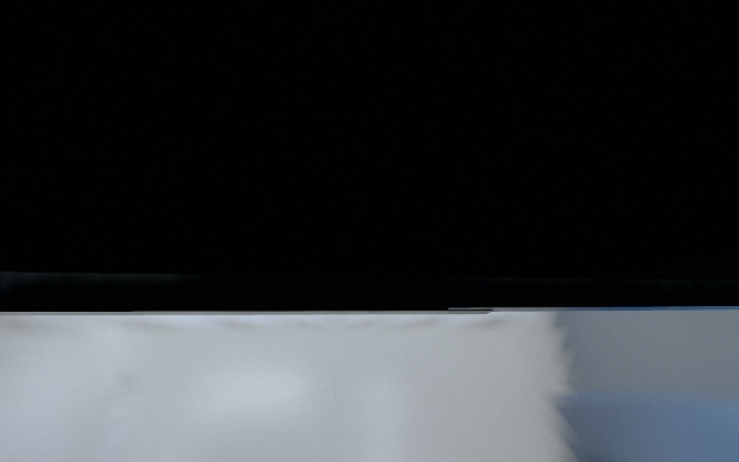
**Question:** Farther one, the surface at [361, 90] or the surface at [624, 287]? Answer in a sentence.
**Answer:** I think the surface at [624, 287].

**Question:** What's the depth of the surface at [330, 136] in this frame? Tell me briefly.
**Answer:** Approximately 560 mm.

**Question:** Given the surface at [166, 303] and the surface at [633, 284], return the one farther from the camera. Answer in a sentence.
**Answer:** That would be the surface at [633, 284].

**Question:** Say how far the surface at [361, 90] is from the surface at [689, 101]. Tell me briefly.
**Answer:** ~481 mm

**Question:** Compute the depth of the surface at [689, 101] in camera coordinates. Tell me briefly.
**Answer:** Estimated at 500 mm.

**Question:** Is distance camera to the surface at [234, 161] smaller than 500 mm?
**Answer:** no

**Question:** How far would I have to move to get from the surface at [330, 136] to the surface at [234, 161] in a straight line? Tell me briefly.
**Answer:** Somewhere around 189 mm.

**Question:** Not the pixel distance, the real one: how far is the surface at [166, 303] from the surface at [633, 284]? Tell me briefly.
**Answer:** ~1727 mm

